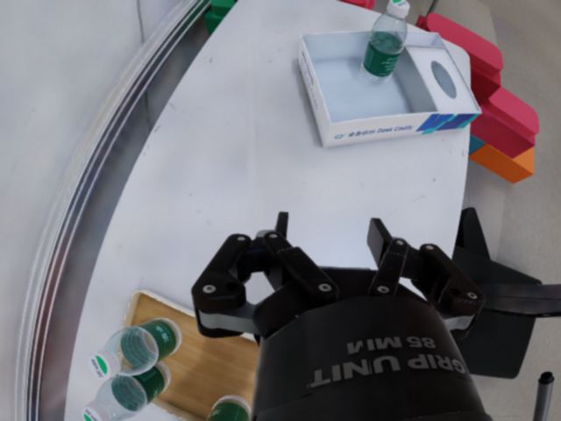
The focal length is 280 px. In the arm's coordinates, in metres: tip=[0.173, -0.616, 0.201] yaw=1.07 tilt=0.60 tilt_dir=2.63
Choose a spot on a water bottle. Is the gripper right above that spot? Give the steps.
Water bottle: pixel (164, 335)
Spot straight below the gripper: (307, 247)
Gap right in the image ≈ -0.192 m
Gap up in the image ≈ -0.146 m
Image right, in the arm's axes = (cos(yaw), sin(yaw)) = (cos(1.07), sin(1.07)) = (0.480, 0.877)
Image up, in the arm's axes = (-sin(yaw), cos(yaw)) = (-0.877, 0.480)
Move = gap right × image right + gap up × image up = -0.192 × (0.480, 0.877) + (-0.146) × (-0.877, 0.480) = (0.036, -0.238) m
Goal = tip + move = (0.173, -0.616) + (0.036, -0.238) = (0.209, -0.854) m
Length of the move = √(0.036² + (-0.238)²) = 0.241 m
Lined up (within 0.02 m)? 0.241 ≥ 0.02, so no
